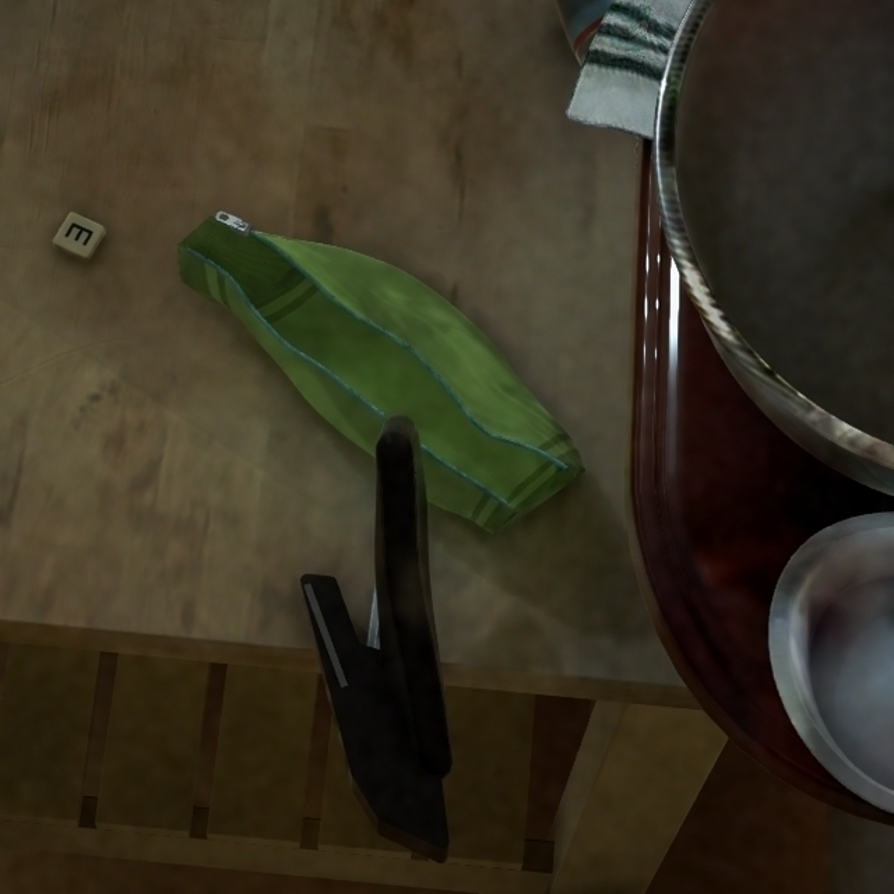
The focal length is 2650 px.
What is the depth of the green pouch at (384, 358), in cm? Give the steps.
Real span ≈ 19.6 cm
Opposite edges: (219, 211), (544, 500)
Span in the image = sqrt((544 - 219)^2 + (500 - 211)^2) = 435 px
Distance from the camera = focal length * real span / span in the image = 2650 * 19.6 / 435 = 119.4 cm
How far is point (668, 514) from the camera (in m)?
1.039
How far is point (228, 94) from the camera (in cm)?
127.5
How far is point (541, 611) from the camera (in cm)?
118.4
